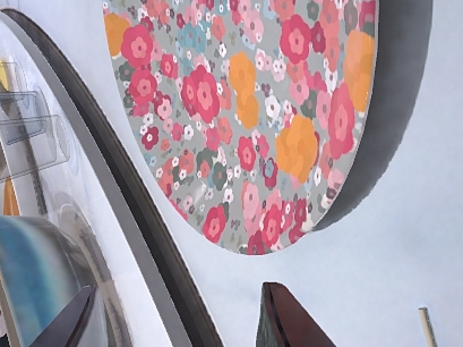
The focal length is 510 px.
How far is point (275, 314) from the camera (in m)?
0.085
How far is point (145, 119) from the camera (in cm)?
31.1
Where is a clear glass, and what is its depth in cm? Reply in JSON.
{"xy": [6, 162], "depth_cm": 41.1}
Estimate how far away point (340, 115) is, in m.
0.163
